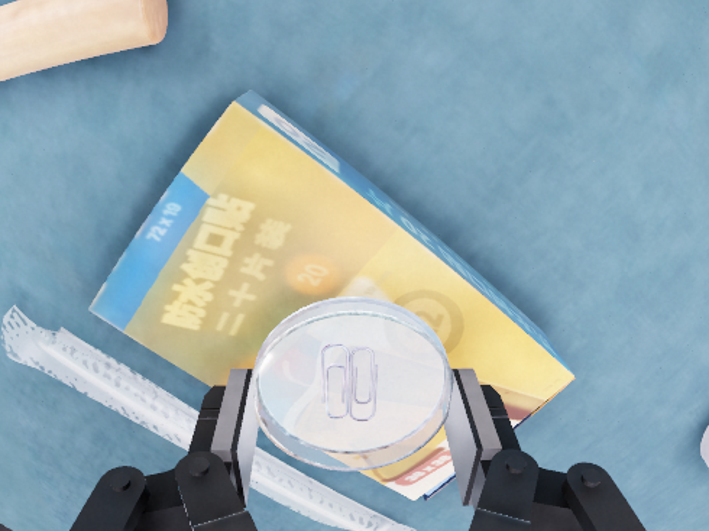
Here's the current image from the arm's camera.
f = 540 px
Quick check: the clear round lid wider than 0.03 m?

yes

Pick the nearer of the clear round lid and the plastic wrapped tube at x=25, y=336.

Of the two, the clear round lid and the plastic wrapped tube at x=25, y=336, the one nearest the camera is the clear round lid.

